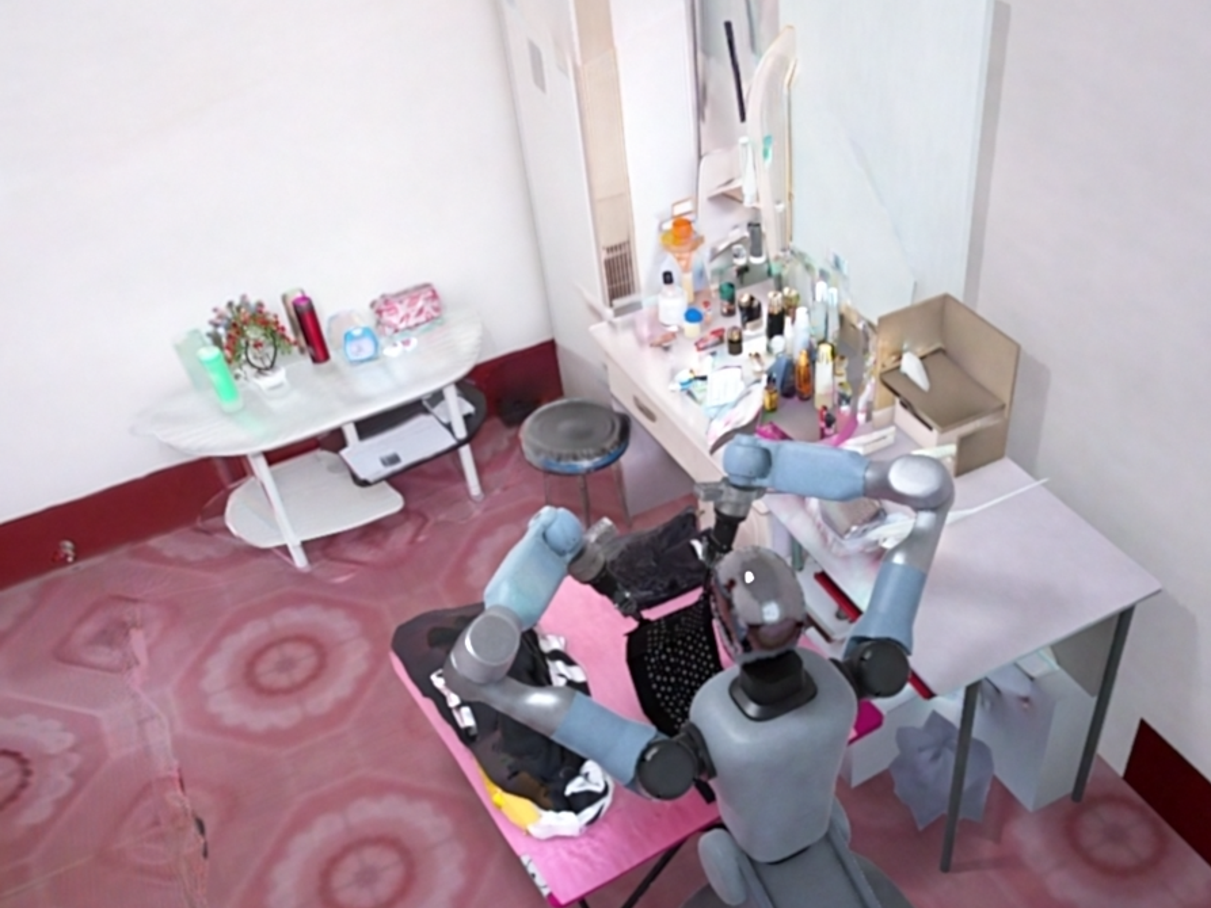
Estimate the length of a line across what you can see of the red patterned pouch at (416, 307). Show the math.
Actual span ≈ 20.6 cm
Edge pixels: (380, 319), (441, 300)
Span in the image = sqrt((441 - 380)^2 + (319 - 300)^2) = 64 px
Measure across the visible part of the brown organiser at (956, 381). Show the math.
Actual span ≈ 32.5 cm
Edge pixels: (874, 374), (1014, 394)
Span in the image = sqrt((1014 - 874)^2 + (394 - 374)^2) = 141 px
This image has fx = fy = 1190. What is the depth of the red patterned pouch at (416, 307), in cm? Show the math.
Distance from the camera = focal length * actual span / span in the image = 1190 * 20.6 / 64 = 383.0 cm
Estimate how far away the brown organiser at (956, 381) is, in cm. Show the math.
Distance from the camera = focal length * actual span / span in the image = 1190 * 32.5 / 141 = 274.3 cm
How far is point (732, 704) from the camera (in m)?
1.957
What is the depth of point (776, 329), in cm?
321.7
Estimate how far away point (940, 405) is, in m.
2.679
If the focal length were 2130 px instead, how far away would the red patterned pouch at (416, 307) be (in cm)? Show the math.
Distance from the camera = focal length * actual span / span in the image = 2130 * 20.6 / 64 = 685.6 cm
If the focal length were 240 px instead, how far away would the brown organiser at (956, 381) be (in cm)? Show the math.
Distance from the camera = focal length * actual span / span in the image = 240 * 32.5 / 141 = 55.3 cm
